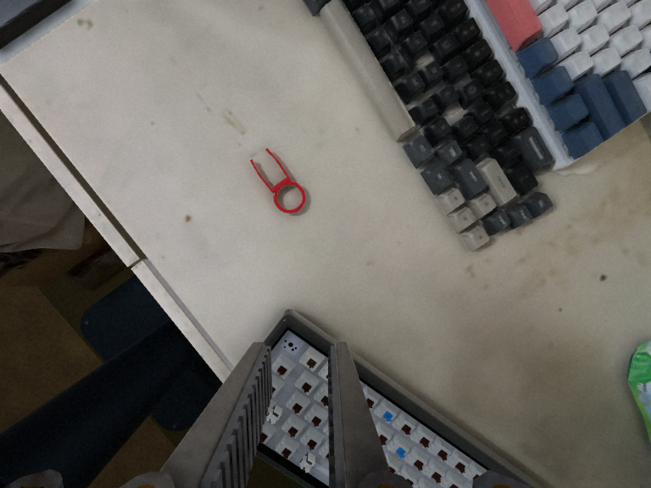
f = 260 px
Q: How far sideways, vertically and forward or back is the black keycap @ 525,184 from the tool tip?
A: 17.9 centimeters right / 8.7 centimeters up / 12.6 centimeters forward
Q: How far sideways, vertically and forward or back is the spot at 520,52 from the tool tip?
A: 15.8 centimeters right / 18.3 centimeters up / 11.6 centimeters forward
Q: How far sideways, vertically and forward or back is the spot at 539,43 from the tool tip?
A: 16.6 centimeters right / 18.5 centimeters up / 10.9 centimeters forward
Q: How far sideways, vertically and forward or back is the spot at 426,151 from the tool tip?
A: 9.3 centimeters right / 11.3 centimeters up / 12.3 centimeters forward
Q: fingertips to the white switch @ 311,363 under 22 centimeters?
A: yes
